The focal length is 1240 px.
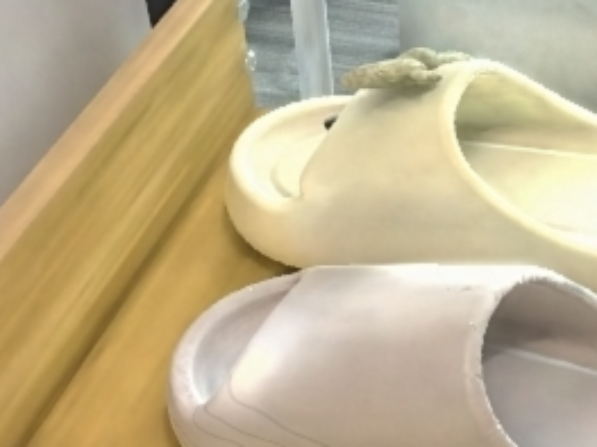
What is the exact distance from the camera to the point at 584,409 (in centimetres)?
44.0

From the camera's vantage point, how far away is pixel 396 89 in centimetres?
51.8

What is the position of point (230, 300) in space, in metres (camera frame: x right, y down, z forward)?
(-0.027, 0.030, 0.486)

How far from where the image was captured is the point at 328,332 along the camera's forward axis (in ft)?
1.39

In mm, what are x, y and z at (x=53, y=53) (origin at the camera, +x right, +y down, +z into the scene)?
(-109, -76, 551)

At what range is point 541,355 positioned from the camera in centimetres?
46.3

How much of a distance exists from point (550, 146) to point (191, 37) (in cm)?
16.7

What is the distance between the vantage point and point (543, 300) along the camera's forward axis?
17.77 inches

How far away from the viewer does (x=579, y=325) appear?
1.494 ft

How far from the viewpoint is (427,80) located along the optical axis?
494 millimetres

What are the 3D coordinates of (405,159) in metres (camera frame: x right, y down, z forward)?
(0.042, -0.025, 0.487)

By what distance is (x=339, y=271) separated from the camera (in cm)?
46.8

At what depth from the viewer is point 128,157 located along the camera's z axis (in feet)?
1.71

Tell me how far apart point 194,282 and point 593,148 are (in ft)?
0.60
